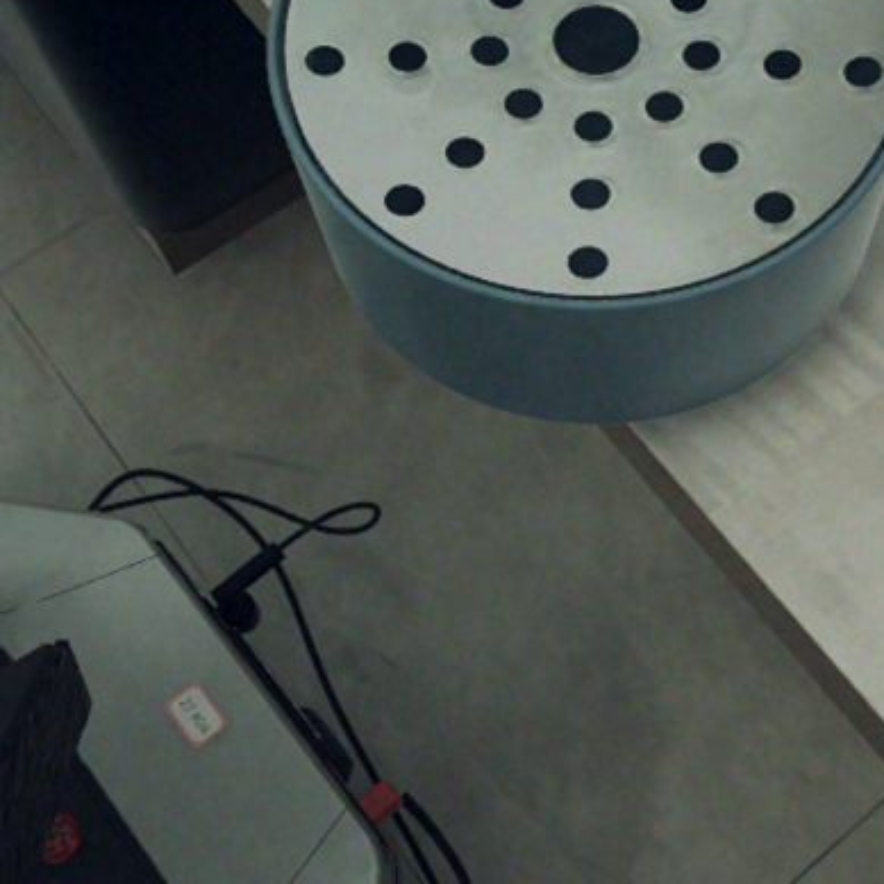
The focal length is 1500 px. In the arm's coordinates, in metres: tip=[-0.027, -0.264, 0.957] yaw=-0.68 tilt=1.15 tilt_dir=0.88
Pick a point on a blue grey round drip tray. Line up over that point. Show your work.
Blue grey round drip tray: at (444, 332)
Spot straight below the gripper: below the image
Gap right in the image: about -0.034 m
Gap up in the image: about 0.091 m
Image right, in the arm's axes = (cos(yaw), sin(yaw)) = (cos(-0.68), sin(-0.68)) = (0.778, -0.629)
Image up, in the arm's axes = (-sin(yaw), cos(yaw)) = (0.629, 0.778)
Move = gap right * image right + gap up * image up = -0.034 * (0.778, -0.629) + 0.091 * (0.629, 0.778) = (0.031, 0.092) m
Target = tip + move = (-0.027, -0.264) + (0.031, 0.092) = (0.004, -0.172) m
Length of the move = sqrt(0.031^2 + 0.092^2) = 0.097 m
Lined up before the move (within 0.02 m)? 0.097 >= 0.02, so no
